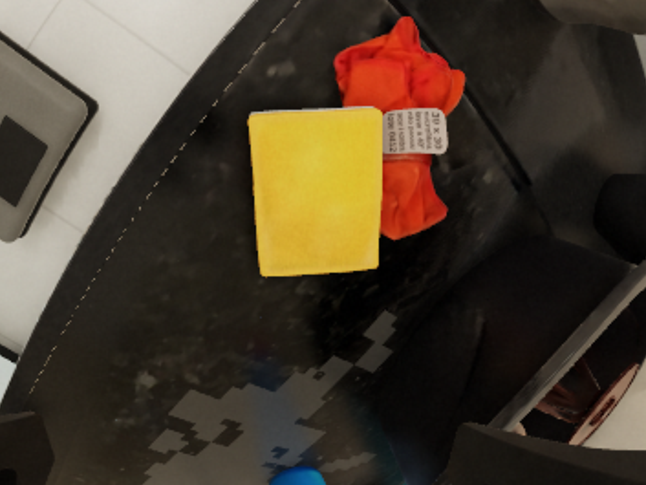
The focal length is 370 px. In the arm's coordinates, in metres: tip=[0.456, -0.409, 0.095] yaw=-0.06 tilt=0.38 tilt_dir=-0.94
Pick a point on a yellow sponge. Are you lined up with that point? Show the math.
Yellow sponge: pixel (308, 220)
Going straight down, the gripper lands at: (190, 194)
Gap right in the picture ~ 0.069 m
Gap up in the picture ~ -0.014 m
Picture right, in the arm's axes = (cos(yaw), sin(yaw)) = (cos(-0.06), sin(-0.06)) = (0.998, -0.060)
Picture up, in the arm's axes = (-sin(yaw), cos(yaw)) = (0.060, 0.998)
Move = gap right * picture right + gap up * picture up = 0.069 * (0.998, -0.060) + (-0.014) * (0.060, 0.998) = (0.068, -0.018) m
New position = tip + move = (0.456, -0.409) + (0.068, -0.018) = (0.524, -0.427) m
Distance to move = sqrt(0.068**2 + (-0.018)**2) = 0.070 m
Lined up (within 0.02 m)? 0.070 >= 0.02, so no
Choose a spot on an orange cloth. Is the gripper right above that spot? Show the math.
Orange cloth: pixel (425, 90)
Going straight down, the gripper lands at: (190, 194)
Gap right in the picture ~ 0.144 m
Gap up in the picture ~ 0.067 m
Picture right, in the arm's axes = (cos(yaw), sin(yaw)) = (cos(-0.06), sin(-0.06)) = (0.998, -0.060)
Picture up, in the arm's axes = (-sin(yaw), cos(yaw)) = (0.060, 0.998)
Move = gap right * picture right + gap up * picture up = 0.144 * (0.998, -0.060) + 0.067 * (0.060, 0.998) = (0.148, 0.058) m
New position = tip + move = (0.456, -0.409) + (0.148, 0.058) = (0.604, -0.351) m
Distance to move = sqrt(0.148**2 + 0.058**2) = 0.159 m
Lined up (within 0.02 m)? 0.159 >= 0.02, so no
